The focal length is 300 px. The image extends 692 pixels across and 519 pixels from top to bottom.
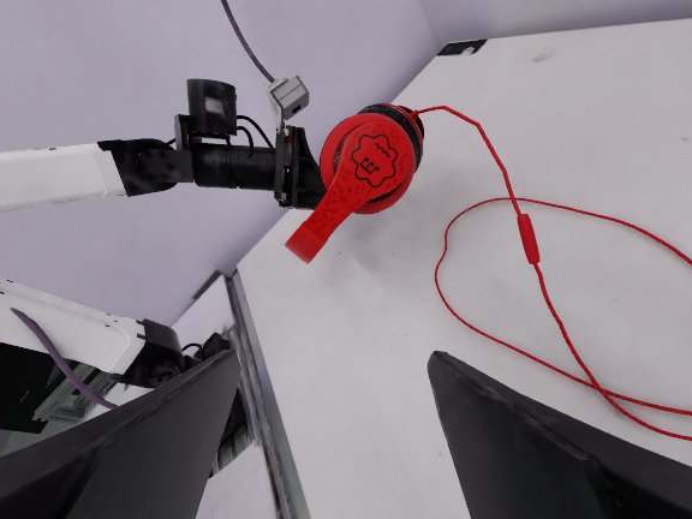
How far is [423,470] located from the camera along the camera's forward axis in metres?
0.280

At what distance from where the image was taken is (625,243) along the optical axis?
0.942ft

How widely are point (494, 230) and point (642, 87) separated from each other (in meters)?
0.232

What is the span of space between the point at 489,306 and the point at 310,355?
24.8 cm

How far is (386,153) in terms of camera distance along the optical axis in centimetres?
24.7

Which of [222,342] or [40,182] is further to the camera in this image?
[222,342]

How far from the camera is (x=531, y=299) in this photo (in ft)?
1.004

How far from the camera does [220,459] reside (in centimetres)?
43.7

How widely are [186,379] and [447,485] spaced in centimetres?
28.1

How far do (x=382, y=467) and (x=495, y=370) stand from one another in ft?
0.487

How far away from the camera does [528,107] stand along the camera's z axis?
444 millimetres

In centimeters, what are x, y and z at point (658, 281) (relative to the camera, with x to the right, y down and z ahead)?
(26.0, 1.8, 25.9)

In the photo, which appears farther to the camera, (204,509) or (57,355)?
(204,509)

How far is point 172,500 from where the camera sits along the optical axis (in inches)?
2.75

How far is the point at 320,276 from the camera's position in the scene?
510 mm

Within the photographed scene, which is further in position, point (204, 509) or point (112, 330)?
point (204, 509)

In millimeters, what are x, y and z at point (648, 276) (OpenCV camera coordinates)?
(257, 15, 265)
